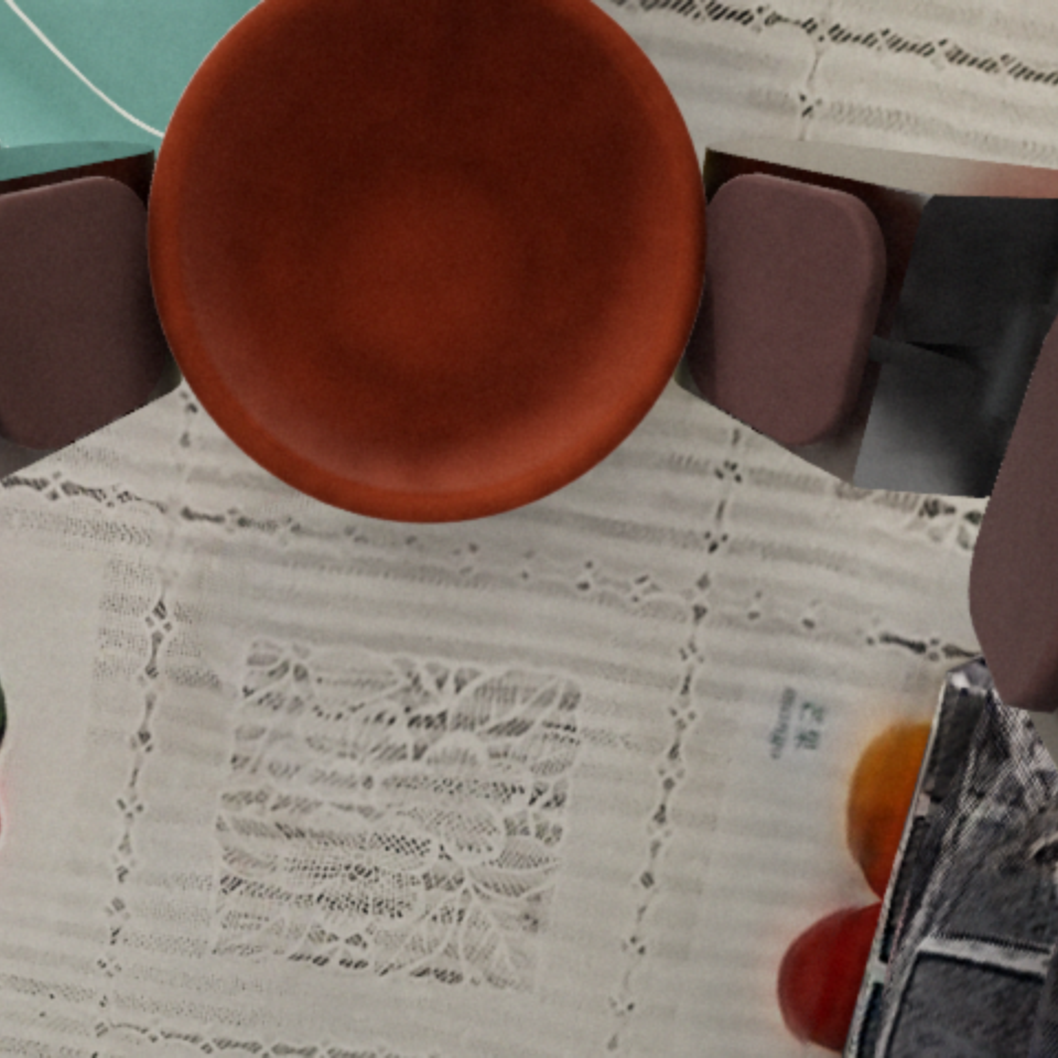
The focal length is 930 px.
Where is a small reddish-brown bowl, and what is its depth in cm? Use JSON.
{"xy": [490, 173], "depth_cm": 14.7}
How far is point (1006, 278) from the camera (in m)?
0.096
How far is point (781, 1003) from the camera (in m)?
0.228
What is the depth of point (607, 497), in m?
0.215
